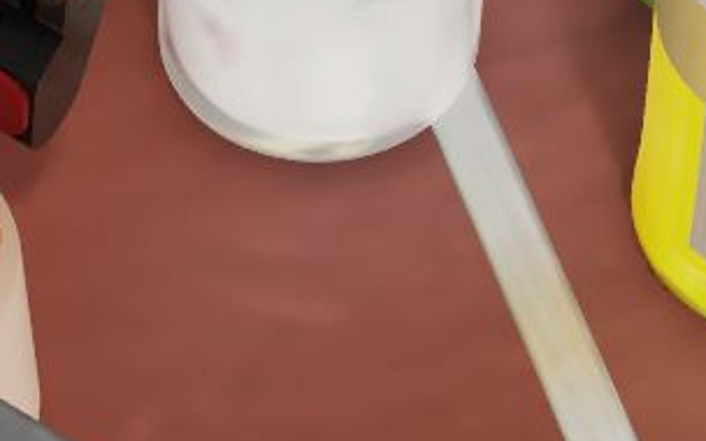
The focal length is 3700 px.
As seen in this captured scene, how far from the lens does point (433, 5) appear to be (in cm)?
106.1

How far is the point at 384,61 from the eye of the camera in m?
1.07

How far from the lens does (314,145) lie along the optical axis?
3.575ft

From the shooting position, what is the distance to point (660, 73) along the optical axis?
1017 millimetres

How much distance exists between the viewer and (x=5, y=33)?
0.98m

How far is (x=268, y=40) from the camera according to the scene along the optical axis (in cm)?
105.5
